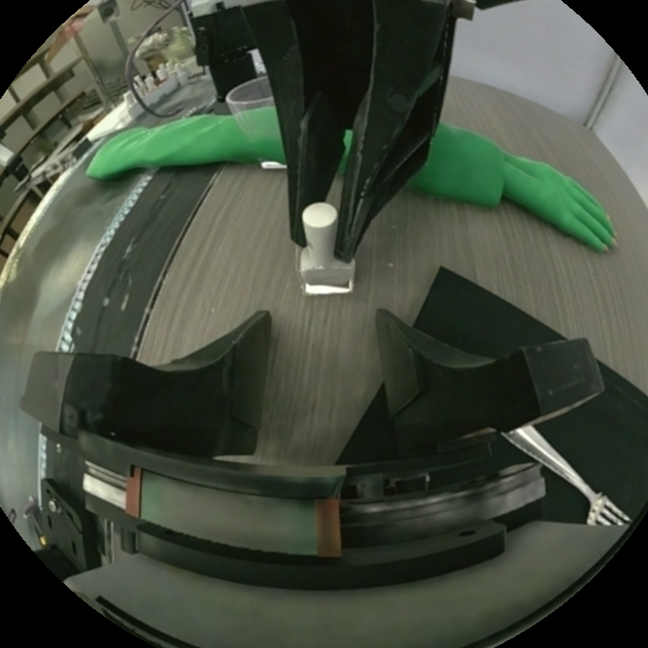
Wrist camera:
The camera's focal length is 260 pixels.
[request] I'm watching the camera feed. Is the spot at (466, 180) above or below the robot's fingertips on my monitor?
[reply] above
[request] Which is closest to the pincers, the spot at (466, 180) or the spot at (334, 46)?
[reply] spot at (334, 46)
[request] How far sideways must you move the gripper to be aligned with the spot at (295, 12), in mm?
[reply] 8 left
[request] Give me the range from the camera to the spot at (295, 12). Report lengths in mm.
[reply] 51
